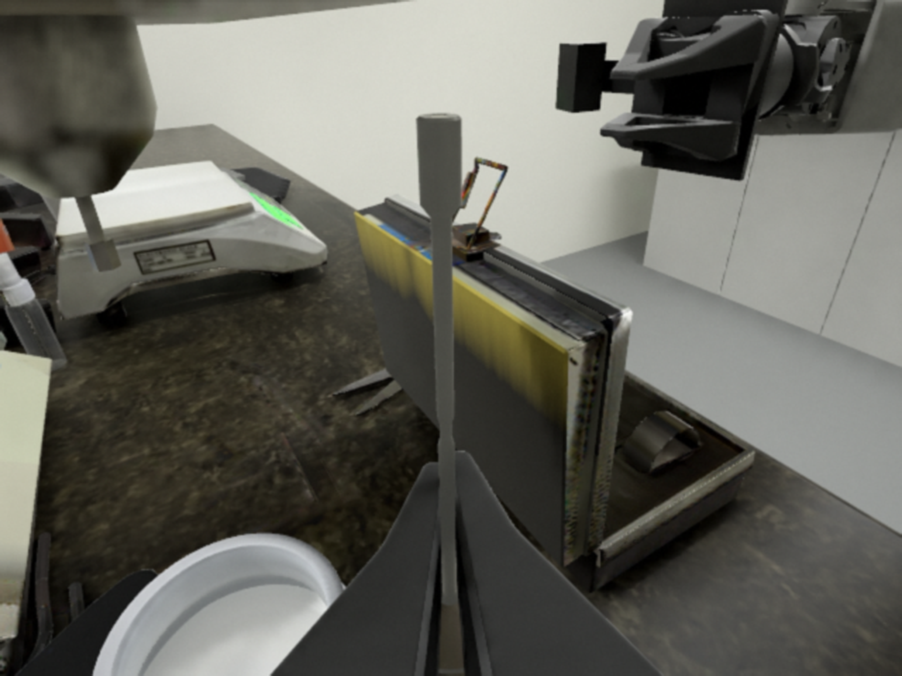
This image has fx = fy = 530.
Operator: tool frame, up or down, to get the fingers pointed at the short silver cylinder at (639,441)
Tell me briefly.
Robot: Shift down.
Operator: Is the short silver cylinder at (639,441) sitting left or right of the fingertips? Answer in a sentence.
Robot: Relative to my fingers, the short silver cylinder at (639,441) is on my right.
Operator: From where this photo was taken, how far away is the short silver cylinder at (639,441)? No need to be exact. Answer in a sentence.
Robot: The camera's distance to the short silver cylinder at (639,441) comes out to 13 in.
